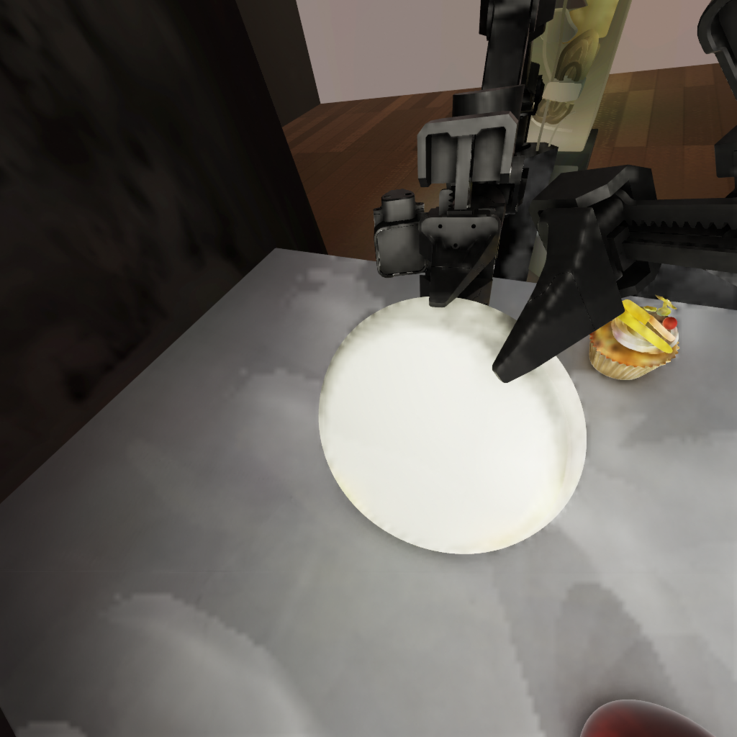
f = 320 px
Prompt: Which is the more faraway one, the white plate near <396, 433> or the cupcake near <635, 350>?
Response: the cupcake

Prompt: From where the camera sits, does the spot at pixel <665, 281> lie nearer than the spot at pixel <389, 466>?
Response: no

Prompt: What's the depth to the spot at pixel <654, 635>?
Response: approx. 20cm

